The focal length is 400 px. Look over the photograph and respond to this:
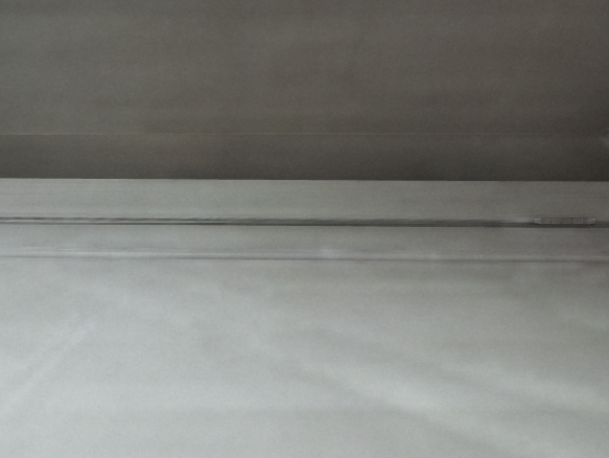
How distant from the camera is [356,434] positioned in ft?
0.920

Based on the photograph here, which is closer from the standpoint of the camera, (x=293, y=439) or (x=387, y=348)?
(x=293, y=439)

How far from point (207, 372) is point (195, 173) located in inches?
21.93

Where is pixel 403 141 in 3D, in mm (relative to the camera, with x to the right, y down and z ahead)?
(193, -176, 970)

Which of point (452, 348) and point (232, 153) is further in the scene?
point (232, 153)

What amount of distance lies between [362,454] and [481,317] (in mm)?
275

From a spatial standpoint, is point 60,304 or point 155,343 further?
point 60,304

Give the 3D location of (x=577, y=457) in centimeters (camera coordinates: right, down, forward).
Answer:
(17.3, 15.3, 29.4)

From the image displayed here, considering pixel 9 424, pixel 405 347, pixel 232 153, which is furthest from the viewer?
pixel 232 153

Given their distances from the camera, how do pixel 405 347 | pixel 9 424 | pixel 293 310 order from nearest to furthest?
1. pixel 9 424
2. pixel 405 347
3. pixel 293 310

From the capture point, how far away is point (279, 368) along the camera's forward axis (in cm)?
34.5

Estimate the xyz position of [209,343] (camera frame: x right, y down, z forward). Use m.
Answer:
(-0.093, 0.112, 0.370)

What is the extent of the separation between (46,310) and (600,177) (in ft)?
3.416

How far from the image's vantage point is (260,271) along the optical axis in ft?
1.843

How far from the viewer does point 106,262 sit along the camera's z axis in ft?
1.771

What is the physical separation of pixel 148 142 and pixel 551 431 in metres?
0.810

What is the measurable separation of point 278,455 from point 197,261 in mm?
370

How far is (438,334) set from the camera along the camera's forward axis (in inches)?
17.35

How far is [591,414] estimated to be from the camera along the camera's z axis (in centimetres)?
34.3

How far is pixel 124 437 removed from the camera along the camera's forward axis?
0.788 feet

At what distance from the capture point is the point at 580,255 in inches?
27.94

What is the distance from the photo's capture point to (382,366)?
369mm

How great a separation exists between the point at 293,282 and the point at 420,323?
159mm
